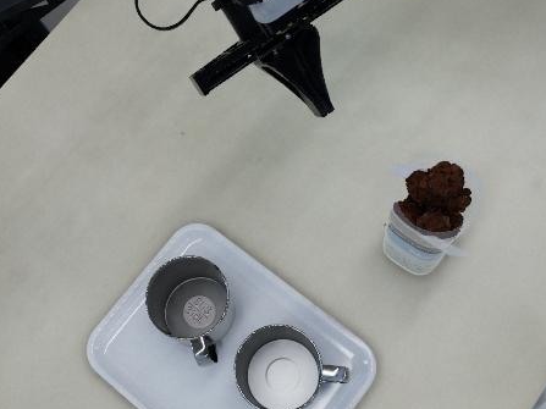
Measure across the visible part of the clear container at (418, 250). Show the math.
Physical size ≈ 7.6 cm
Edge pixels: (387, 209), (476, 217)
Size in the image = √((476 - 387)² + (217 - 209)²) = 89 px
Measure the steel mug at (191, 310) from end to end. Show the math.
Physical size ≈ 7.9 cm
Edge pixels: (169, 336), (223, 275)
Size in the image = √((223 - 169)² + (336 - 275)²) = 81 px
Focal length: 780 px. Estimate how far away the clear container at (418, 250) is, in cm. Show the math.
Depth = focal length × physical size / size in the image = 780 × 7.6 / 89 = 66.6 cm
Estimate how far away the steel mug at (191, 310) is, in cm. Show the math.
Depth = focal length × physical size / size in the image = 780 × 7.9 / 81 = 76.1 cm
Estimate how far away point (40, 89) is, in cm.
95.0
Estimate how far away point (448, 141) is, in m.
0.877
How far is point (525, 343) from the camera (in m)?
0.796
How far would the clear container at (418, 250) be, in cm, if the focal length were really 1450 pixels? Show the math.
Depth = focal length × physical size / size in the image = 1450 × 7.6 / 89 = 123.8 cm
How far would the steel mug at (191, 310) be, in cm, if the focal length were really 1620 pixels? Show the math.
Depth = focal length × physical size / size in the image = 1620 × 7.9 / 81 = 158.0 cm
